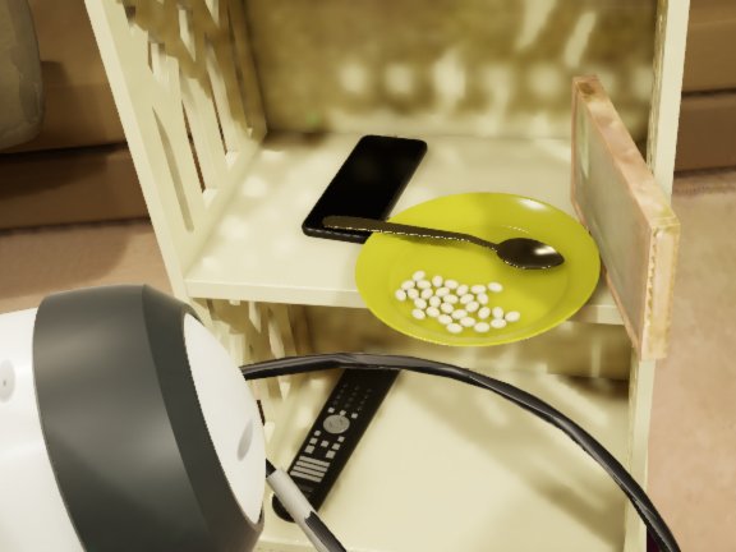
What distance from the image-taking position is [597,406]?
109.4 centimetres

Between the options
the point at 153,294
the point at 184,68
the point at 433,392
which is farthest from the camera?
the point at 433,392

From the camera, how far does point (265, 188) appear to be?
0.932m

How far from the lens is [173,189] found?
31.86 inches

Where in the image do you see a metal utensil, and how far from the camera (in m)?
(530, 257), 0.804 m

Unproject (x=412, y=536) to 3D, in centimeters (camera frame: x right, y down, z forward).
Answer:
(4.4, 25.6, 99.1)

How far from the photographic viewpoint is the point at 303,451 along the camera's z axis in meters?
1.064

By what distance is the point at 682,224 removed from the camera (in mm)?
2197

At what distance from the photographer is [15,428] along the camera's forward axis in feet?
0.872

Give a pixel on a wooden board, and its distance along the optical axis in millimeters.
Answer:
(601, 168), 749 millimeters

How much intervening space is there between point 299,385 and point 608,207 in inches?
20.60

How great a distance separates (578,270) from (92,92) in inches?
62.59

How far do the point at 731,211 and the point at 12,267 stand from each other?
5.375ft

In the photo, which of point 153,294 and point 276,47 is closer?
point 153,294

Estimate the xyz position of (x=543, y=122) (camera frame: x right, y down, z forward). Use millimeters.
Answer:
(164, -144, 935)

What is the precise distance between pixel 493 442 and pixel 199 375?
2.685ft

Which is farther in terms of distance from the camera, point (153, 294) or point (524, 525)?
point (524, 525)

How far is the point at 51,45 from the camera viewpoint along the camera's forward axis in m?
2.214

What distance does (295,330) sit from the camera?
1140 millimetres
